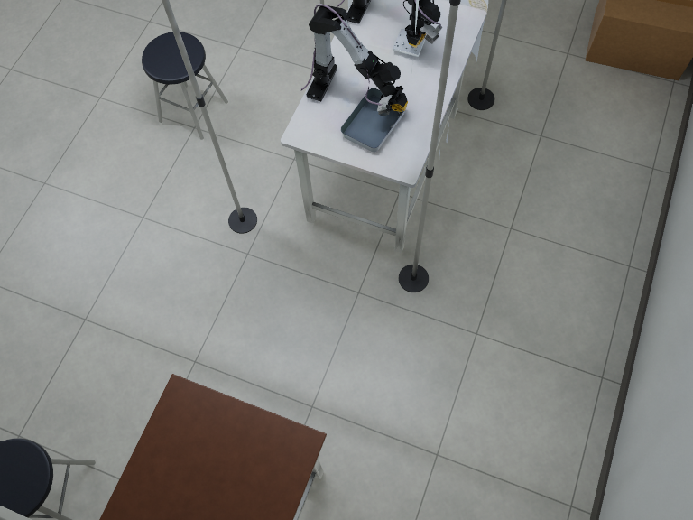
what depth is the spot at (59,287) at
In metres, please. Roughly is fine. 3.5
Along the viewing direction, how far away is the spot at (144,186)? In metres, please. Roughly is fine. 3.7
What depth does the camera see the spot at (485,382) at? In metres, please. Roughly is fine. 3.2
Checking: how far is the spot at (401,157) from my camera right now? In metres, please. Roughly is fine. 2.8
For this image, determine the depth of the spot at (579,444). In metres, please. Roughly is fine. 3.1
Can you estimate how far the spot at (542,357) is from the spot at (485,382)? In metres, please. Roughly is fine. 0.3
